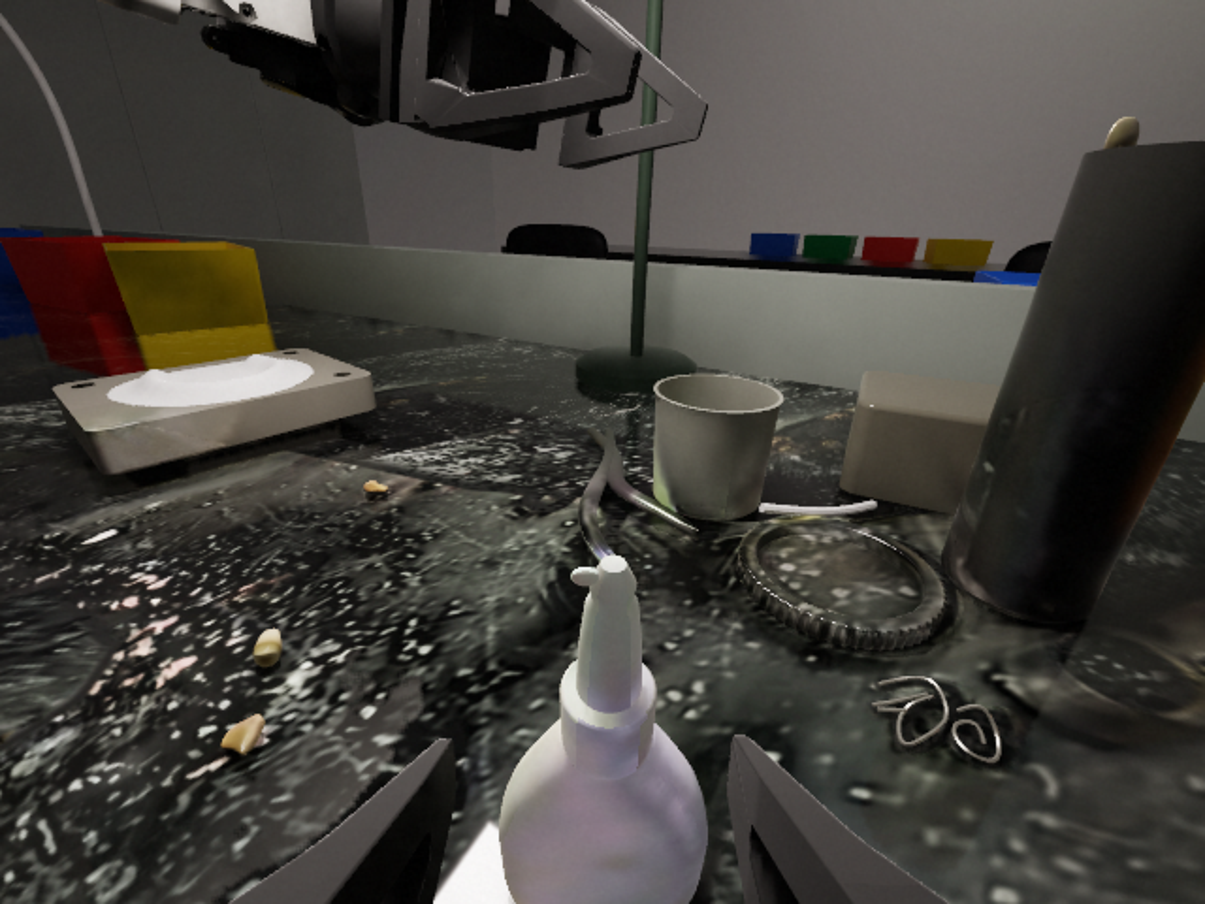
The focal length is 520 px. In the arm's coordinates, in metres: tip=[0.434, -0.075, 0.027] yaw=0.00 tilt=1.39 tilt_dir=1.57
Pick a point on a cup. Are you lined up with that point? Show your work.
Cup: at (723, 466)
Spot straight below the gripper: (589, 862)
Gap right in the picture ≈ 0.055 m
Gap up in the picture ≈ 0.140 m
Picture right, in the arm's axes = (cos(yaw), sin(yaw)) = (cos(0.00), sin(0.00)) = (1.000, 0.000)
Picture up, in the arm's axes = (-sin(yaw), cos(yaw)) = (0.000, 1.000)
Move = gap right * picture right + gap up * picture up = 0.055 * (1.000, 0.000) + 0.140 * (0.000, 1.000) = (0.055, 0.140) m
New position = tip + move = (0.434, -0.075) + (0.055, 0.140) = (0.489, 0.065) m
Distance to move = sqrt(0.055^2 + 0.140^2) = 0.150 m
Lined up (within 0.02 m)? 0.150 >= 0.02, so no
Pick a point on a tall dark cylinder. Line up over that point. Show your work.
Tall dark cylinder: at (1143, 204)
Spot straight below the gripper: (589, 862)
Gap right in the picture ≈ 0.145 m
Gap up in the picture ≈ 0.087 m
Picture right, in the arm's axes = (cos(yaw), sin(yaw)) = (cos(0.00), sin(0.00)) = (1.000, 0.000)
Picture up, in the arm's axes = (-sin(yaw), cos(yaw)) = (0.000, 1.000)
Move = gap right * picture right + gap up * picture up = 0.145 * (1.000, 0.000) + 0.087 * (0.000, 1.000) = (0.145, 0.087) m
New position = tip + move = (0.434, -0.075) + (0.145, 0.087) = (0.579, 0.012) m
Distance to move = sqrt(0.145^2 + 0.087^2) = 0.169 m
Lined up before moving (within 0.02 m)? 0.169 >= 0.02, so no
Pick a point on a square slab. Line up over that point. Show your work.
Square slab: at (317, 392)
Spot straight below the gripper: (589, 862)
Gap right in the picture ≈ -0.169 m
Gap up in the picture ≈ 0.229 m
Picture right, in the arm's axes = (cos(yaw), sin(yaw)) = (cos(0.00), sin(0.00)) = (1.000, 0.000)
Picture up, in the arm's axes = (-sin(yaw), cos(yaw)) = (0.000, 1.000)
Move = gap right * picture right + gap up * picture up = -0.169 * (1.000, 0.000) + 0.229 * (0.000, 1.000) = (-0.169, 0.229) m
New position = tip + move = (0.434, -0.075) + (-0.169, 0.229) = (0.265, 0.154) m
Distance to move = sqrt((-0.169)^2 + 0.229^2) = 0.285 m
Lined up before moving (within 0.02 m)? 0.285 >= 0.02, so no
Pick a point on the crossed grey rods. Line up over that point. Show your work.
Crossed grey rods: at (588, 520)
Spot straight below the gripper: (589, 862)
Gap right in the picture ≈ -0.004 m
Gap up in the picture ≈ 0.124 m
Picture right, in the arm's axes = (cos(yaw), sin(yaw)) = (cos(0.00), sin(0.00)) = (1.000, 0.000)
Picture up, in the arm's axes = (-sin(yaw), cos(yaw)) = (0.000, 1.000)
Move = gap right * picture right + gap up * picture up = -0.004 * (1.000, 0.000) + 0.124 * (0.000, 1.000) = (-0.004, 0.124) m
New position = tip + move = (0.434, -0.075) + (-0.004, 0.124) = (0.430, 0.049) m
Distance to move = sqrt((-0.004)^2 + 0.124^2) = 0.124 m
Lined up before moving (within 0.02 m)? 0.124 >= 0.02, so no
